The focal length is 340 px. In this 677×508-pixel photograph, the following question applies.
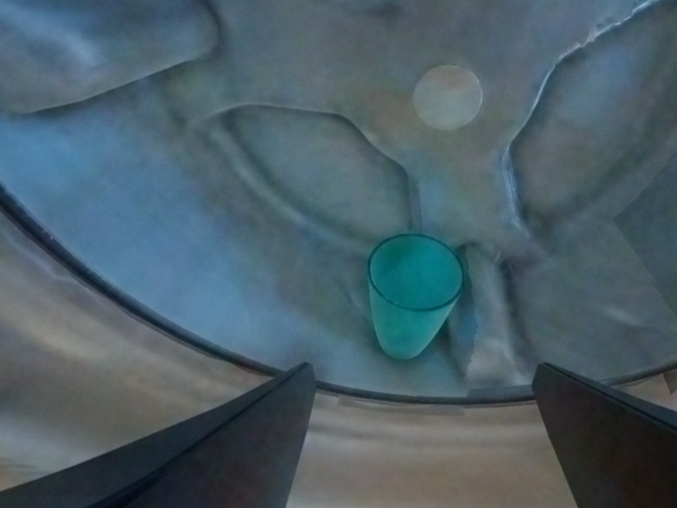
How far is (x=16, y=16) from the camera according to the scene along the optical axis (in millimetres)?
83

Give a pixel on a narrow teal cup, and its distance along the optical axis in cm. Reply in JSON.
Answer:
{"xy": [402, 289], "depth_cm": 17.0}

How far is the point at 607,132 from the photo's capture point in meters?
0.129

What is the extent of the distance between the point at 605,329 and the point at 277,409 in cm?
13.7

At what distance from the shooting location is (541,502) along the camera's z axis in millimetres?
131

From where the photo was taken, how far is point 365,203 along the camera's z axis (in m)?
0.190

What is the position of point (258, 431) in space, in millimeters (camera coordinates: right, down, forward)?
(-12, 32, 73)

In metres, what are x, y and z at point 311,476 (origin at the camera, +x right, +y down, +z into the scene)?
(-0.004, 0.088, 0.156)

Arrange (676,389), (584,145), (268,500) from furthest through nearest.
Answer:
(584,145) → (676,389) → (268,500)

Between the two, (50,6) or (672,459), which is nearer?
(672,459)

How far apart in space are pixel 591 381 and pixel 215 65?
15.9 centimetres

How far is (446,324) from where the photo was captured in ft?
0.578

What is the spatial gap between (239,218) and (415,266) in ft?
0.289

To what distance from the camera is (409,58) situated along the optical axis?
0.116 metres

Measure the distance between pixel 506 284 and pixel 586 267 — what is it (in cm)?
4.0

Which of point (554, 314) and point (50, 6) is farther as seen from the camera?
point (554, 314)

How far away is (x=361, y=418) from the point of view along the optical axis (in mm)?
157

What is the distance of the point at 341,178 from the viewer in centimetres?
18.1
